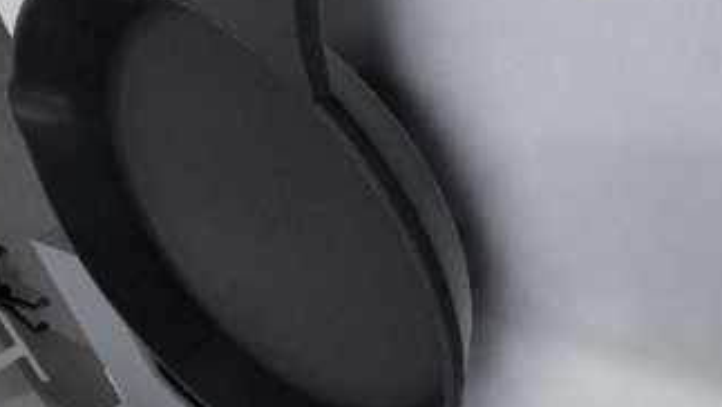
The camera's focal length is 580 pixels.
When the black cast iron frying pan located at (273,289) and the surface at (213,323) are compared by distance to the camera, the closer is the black cast iron frying pan located at (273,289).
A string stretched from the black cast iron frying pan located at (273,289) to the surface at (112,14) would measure 124 millimeters.
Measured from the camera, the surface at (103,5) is 217 millimeters away.
